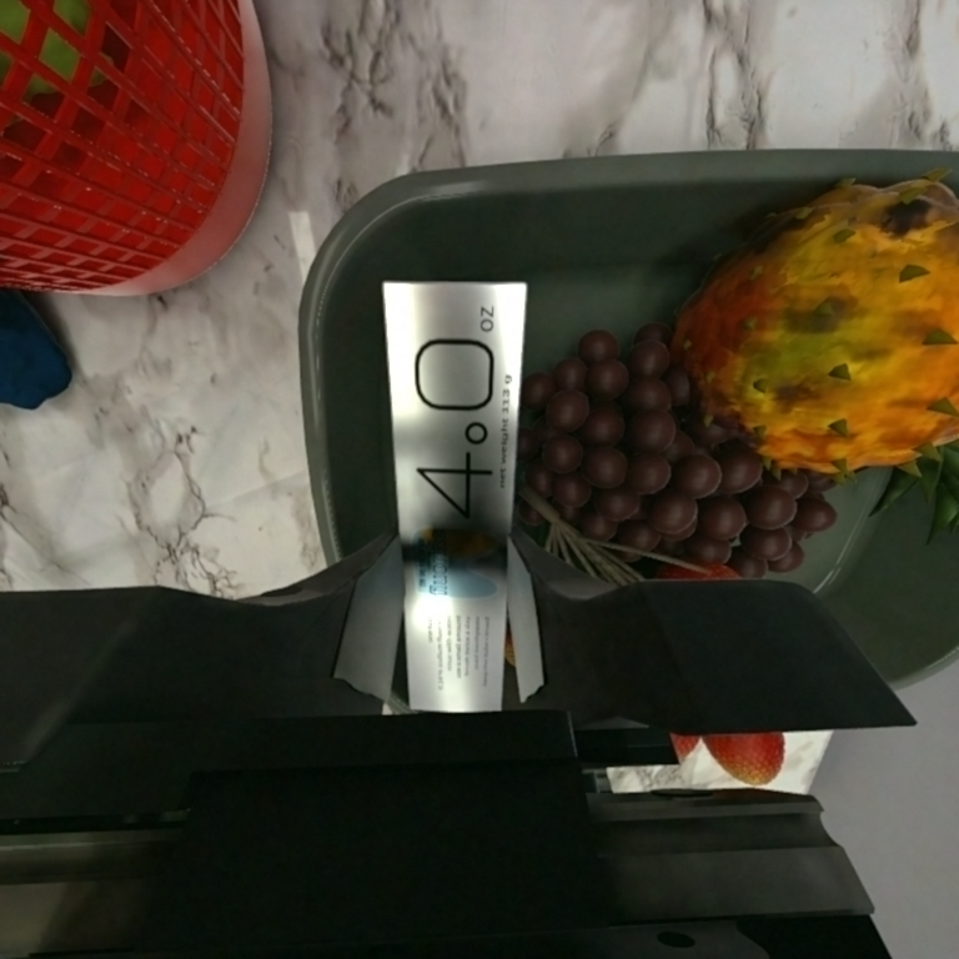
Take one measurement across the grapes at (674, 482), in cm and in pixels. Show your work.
True span ≈ 15.2 cm
Edges: (552, 370), (771, 571)
Span in the image = √((771 - 552)² + (571 - 370)²) = 297 px
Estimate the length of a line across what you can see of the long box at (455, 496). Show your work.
True span ≈ 4.6 cm
Edges: (396, 496), (514, 496)
Span in the image = 514 - 396 = 118 px
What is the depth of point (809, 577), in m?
0.230
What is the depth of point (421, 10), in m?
0.133
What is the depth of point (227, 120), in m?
0.136
